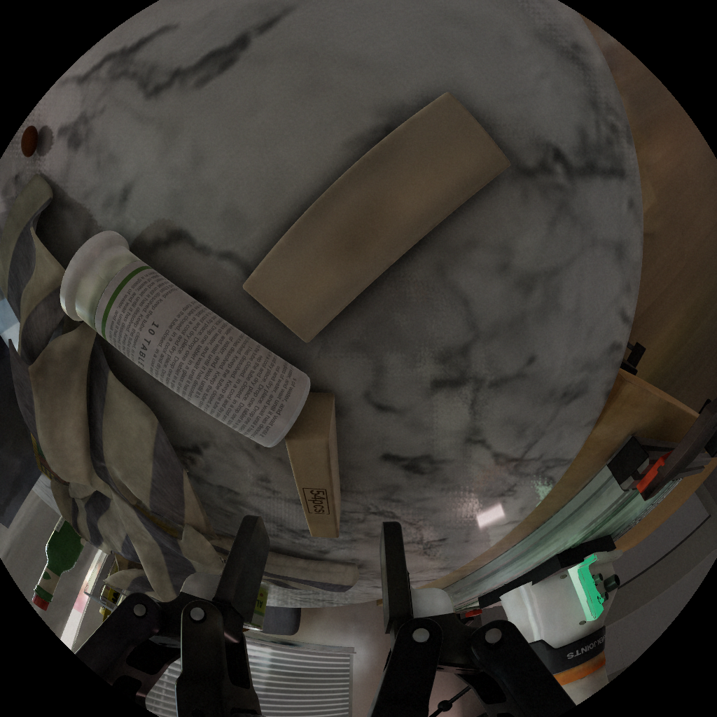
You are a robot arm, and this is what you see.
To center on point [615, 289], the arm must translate right.
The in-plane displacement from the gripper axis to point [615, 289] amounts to 12.0 centimeters right and 9.3 centimeters up.
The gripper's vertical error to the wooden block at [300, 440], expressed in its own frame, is 4.0 centimeters up.
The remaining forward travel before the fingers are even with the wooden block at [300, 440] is 0.5 centimeters.
